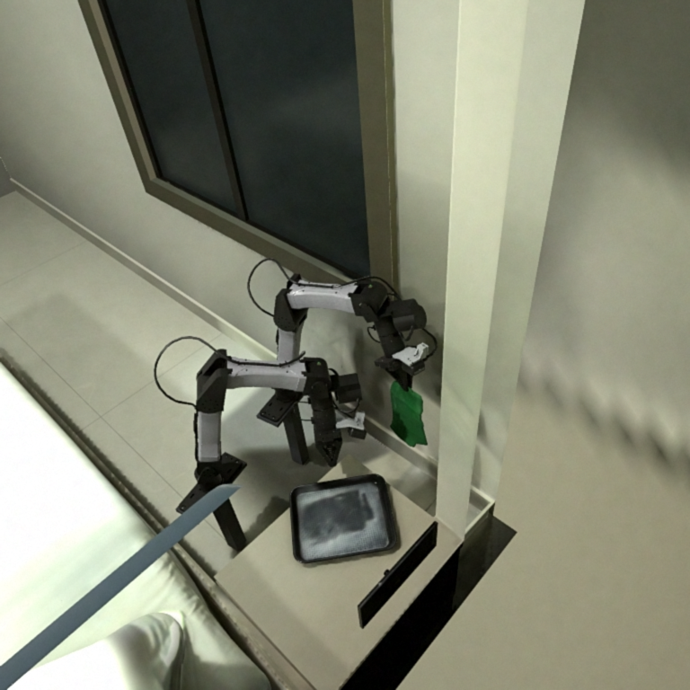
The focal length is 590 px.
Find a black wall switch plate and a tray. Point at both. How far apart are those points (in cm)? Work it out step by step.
Black wall switch plate: pixel (364, 607), depth ≈ 111.2 cm
Tray: pixel (314, 514), depth ≈ 147.6 cm
Offset in the image plane ≈ 13.5 cm
Depth offset = 147.6 − 111.2 = 36.4 cm
Total distance = √(offset in the image plane² + depth offset²) = √(13.5² + 36.4²) = 38.8 cm
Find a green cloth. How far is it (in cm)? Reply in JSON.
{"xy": [405, 422], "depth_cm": 157.9}
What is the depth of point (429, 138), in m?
1.188
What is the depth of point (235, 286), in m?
2.234
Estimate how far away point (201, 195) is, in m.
2.059
